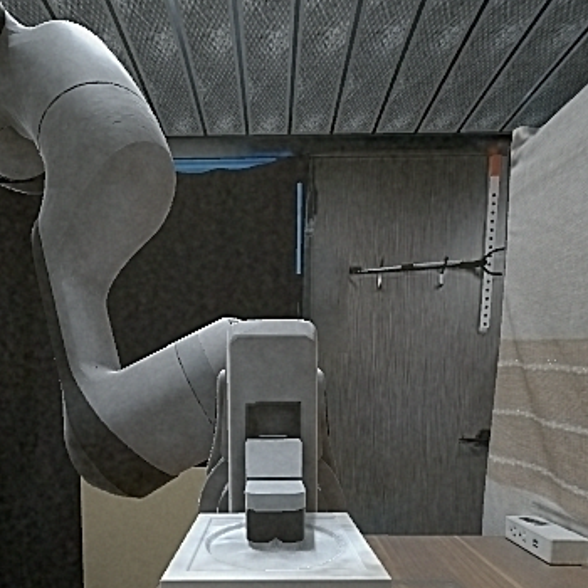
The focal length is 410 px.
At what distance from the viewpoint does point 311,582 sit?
0.245 feet

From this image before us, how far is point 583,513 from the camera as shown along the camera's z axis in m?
0.658

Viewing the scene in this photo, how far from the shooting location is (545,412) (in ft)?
2.658

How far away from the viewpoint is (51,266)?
339 mm

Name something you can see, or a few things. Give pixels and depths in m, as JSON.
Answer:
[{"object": "white power outlet box", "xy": [568, 553], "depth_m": 0.613}]

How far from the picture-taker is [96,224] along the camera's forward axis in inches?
14.07

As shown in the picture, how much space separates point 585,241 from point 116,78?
2.543ft

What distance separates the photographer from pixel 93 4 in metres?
1.623

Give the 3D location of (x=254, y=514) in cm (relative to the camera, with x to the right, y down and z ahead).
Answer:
(-1.1, 6.5, 10.0)

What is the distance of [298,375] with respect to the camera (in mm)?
157

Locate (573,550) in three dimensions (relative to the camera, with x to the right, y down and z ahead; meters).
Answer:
(0.481, 0.455, 0.615)

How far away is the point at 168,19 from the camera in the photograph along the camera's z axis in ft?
5.544
